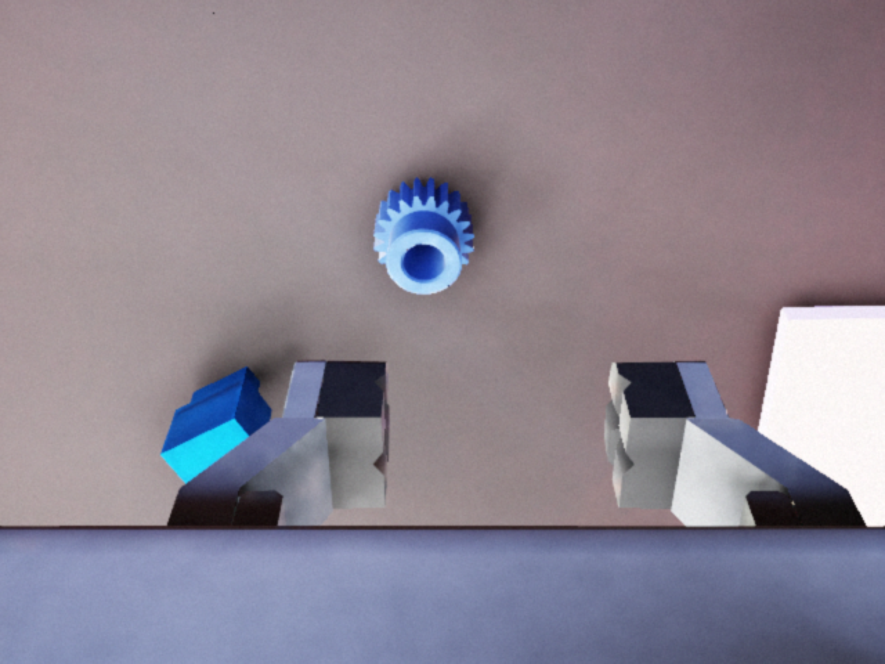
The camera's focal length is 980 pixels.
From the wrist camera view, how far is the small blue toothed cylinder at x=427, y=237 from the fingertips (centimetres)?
5.2
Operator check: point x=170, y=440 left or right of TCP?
left
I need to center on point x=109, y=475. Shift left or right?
left
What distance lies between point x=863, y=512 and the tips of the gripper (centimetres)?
15.1
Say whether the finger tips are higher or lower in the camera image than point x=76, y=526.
higher
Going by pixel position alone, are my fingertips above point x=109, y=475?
yes
